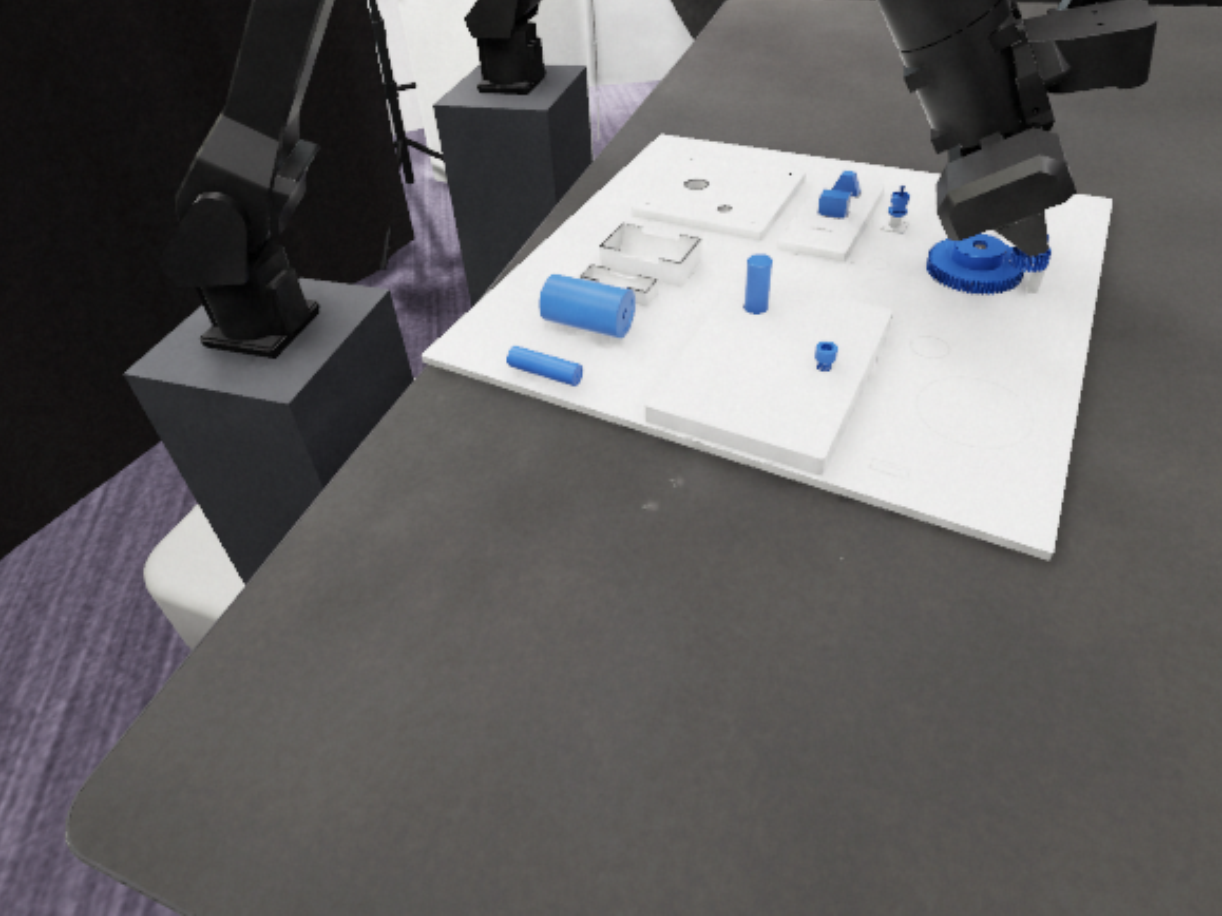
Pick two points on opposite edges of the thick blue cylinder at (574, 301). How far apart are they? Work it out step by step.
Real span ≈ 6.5 cm
Edges: (540, 293), (634, 316)
Apparent span = √((634 - 540)² + (316 - 293)²) = 97 px
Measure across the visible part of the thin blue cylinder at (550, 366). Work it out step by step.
Real span ≈ 5.2 cm
Edges: (506, 354), (582, 376)
Apparent span = √((582 - 506)² + (376 - 354)²) = 79 px
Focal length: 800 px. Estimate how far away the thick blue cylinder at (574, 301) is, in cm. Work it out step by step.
Distance = focal length · real span / apparent span = 800 · 6.5 / 97 = 53.6 cm
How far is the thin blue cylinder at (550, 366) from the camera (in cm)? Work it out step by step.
Distance = focal length · real span / apparent span = 800 · 5.2 / 79 = 52.7 cm
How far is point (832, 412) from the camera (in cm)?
45.0
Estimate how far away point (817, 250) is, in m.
0.591
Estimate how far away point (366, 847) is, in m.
0.316
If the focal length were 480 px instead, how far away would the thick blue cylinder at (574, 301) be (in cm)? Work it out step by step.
Distance = focal length · real span / apparent span = 480 · 6.5 / 97 = 32.2 cm
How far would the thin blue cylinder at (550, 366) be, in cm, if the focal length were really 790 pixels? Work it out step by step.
Distance = focal length · real span / apparent span = 790 · 5.2 / 79 = 52.0 cm
